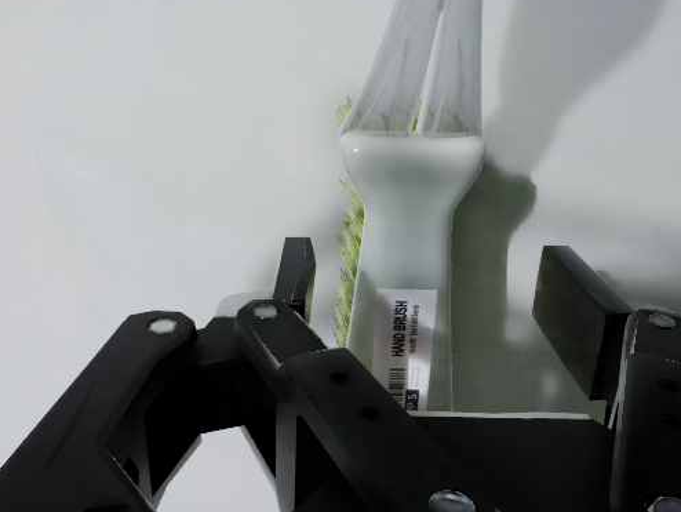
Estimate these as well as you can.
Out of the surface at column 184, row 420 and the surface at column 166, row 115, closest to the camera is the surface at column 184, row 420.
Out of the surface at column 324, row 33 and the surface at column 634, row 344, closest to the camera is the surface at column 634, row 344.
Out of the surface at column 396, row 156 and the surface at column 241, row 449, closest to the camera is the surface at column 396, row 156.
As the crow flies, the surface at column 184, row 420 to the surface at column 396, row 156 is 8.0 centimeters.
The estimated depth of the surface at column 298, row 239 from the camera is 16.0 centimeters.
